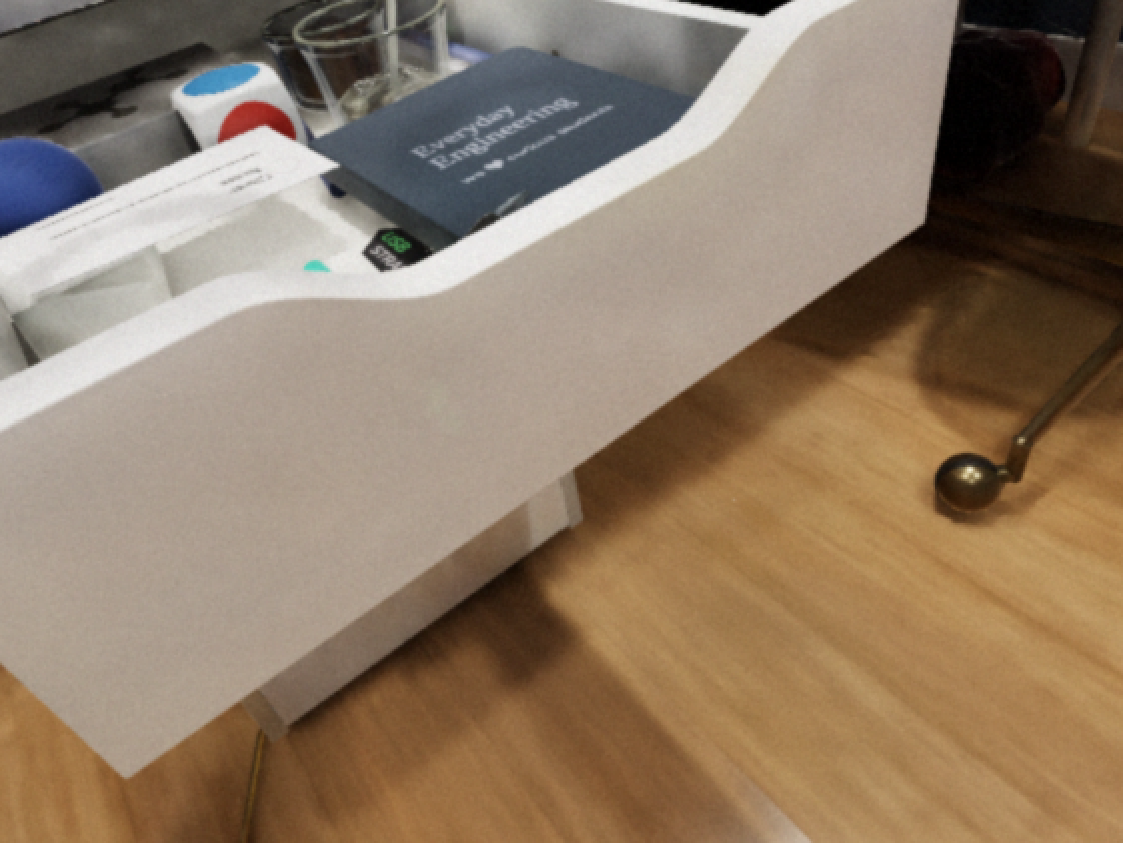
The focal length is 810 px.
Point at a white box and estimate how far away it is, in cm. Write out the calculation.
Pixel: (71, 267)
Opposite edges: (4, 308), (320, 156)
Span in the image = √((320 − 4)² + (308 − 156)²) = 351 px
Actual span ≈ 13.8 cm
Depth = focal length × actual span ÷ span in the image = 810 × 13.8 ÷ 351 = 31.8 cm
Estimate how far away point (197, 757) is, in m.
0.729
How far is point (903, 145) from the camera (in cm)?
28.7
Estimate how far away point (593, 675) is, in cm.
72.4
